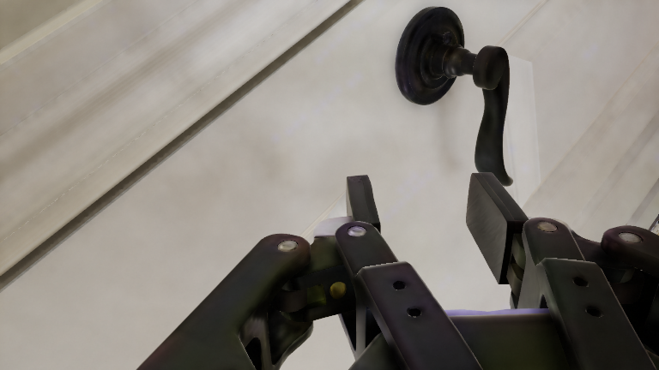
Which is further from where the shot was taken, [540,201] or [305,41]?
[540,201]

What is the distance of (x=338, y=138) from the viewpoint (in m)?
0.295

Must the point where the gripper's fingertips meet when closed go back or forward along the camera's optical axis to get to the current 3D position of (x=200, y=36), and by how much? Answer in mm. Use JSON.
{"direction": "forward", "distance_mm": 35}

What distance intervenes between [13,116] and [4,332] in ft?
0.329

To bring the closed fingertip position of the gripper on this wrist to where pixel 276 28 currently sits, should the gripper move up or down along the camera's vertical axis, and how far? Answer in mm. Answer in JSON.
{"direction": "up", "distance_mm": 82}

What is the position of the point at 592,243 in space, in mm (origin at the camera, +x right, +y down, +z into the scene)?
(71, 16, 127)

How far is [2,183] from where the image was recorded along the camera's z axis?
177 mm

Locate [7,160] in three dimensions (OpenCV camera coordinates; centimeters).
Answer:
(-11.8, -0.9, 17.3)

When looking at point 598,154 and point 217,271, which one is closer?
point 217,271

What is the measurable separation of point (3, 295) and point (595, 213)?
28.48 inches

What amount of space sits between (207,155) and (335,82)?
8.9 centimetres

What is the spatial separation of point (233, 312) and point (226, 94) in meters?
0.152

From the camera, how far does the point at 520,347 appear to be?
0.089 metres

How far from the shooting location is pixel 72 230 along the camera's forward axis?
0.210 m

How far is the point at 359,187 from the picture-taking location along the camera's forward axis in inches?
6.11

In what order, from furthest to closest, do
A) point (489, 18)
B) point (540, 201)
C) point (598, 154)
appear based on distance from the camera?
point (598, 154) → point (540, 201) → point (489, 18)

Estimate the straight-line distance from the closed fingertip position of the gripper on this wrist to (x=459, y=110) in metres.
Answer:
0.221

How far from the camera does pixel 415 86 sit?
1.039 ft

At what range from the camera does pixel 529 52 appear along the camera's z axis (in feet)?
1.370

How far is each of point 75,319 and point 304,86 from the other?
0.541 feet

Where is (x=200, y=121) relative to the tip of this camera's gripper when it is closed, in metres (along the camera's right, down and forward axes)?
(-0.098, -0.038, 0.069)

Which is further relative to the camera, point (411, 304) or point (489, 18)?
point (489, 18)

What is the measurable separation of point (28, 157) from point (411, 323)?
16.3 centimetres

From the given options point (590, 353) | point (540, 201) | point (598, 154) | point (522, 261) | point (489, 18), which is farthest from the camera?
point (598, 154)

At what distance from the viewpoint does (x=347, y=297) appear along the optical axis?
124 millimetres

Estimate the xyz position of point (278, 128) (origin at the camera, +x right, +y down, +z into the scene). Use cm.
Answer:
(-2.8, -3.1, 26.2)

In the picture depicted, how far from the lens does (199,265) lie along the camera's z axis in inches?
10.22
